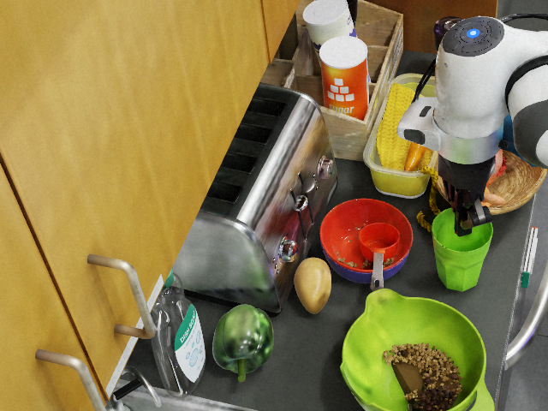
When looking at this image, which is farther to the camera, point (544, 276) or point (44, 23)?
point (544, 276)

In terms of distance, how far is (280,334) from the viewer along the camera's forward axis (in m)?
1.44

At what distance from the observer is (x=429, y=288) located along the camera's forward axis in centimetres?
146.8

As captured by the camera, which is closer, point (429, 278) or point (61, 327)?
point (61, 327)

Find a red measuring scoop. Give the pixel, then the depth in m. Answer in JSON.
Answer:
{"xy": [371, 236], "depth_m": 1.512}

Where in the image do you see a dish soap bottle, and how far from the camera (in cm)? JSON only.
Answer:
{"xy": [174, 348], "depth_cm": 129.2}

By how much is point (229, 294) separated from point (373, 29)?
632 mm

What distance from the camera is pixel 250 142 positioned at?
141.3 centimetres

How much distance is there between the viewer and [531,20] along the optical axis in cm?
186.0

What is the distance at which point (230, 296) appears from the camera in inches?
57.02

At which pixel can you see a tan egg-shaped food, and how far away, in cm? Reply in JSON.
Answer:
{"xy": [315, 283], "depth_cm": 141.8}

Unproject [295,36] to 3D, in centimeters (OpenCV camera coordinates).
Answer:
(3.7, -29.0, 168.4)

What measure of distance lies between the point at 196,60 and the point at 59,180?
0.26 meters

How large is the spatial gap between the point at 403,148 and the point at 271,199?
0.31 m

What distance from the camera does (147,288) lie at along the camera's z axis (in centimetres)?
88.8

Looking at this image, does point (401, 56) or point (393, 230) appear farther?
point (401, 56)

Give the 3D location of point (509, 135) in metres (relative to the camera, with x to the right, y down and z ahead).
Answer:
(0.302, -0.090, 1.260)

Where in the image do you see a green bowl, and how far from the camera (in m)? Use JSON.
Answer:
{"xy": [380, 368], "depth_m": 1.370}

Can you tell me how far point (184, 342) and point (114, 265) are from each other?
566 millimetres

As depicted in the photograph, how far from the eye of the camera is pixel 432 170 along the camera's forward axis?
151.7 centimetres

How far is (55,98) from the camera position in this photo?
0.67 meters
